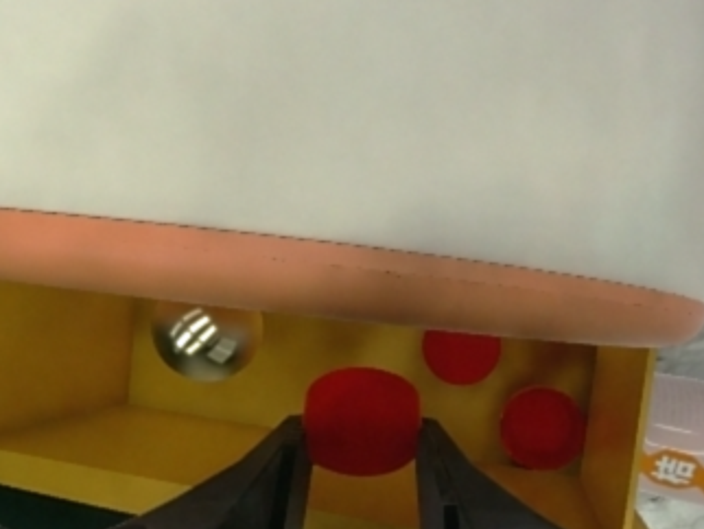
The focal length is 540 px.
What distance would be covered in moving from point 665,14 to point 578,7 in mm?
19

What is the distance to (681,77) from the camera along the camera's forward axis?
91 millimetres

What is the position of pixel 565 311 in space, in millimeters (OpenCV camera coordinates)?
(33, 8, 80)

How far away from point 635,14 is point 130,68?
0.074 metres

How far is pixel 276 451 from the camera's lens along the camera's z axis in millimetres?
111

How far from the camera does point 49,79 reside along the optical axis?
0.272 feet

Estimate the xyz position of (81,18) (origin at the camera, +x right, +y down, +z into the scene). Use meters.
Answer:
(-0.036, -0.032, 0.082)

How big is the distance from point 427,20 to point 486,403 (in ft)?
0.543

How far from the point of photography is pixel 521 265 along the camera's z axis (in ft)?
0.253

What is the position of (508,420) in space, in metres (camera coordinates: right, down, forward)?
(0.063, 0.063, 0.205)

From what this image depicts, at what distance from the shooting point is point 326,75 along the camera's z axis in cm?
7.6

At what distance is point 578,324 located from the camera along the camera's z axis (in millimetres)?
82

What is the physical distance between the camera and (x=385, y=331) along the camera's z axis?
224 mm

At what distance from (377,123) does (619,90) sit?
39 mm

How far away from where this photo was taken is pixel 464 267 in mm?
74

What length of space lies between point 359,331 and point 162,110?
159 mm

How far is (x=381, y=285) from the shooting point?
0.074 m
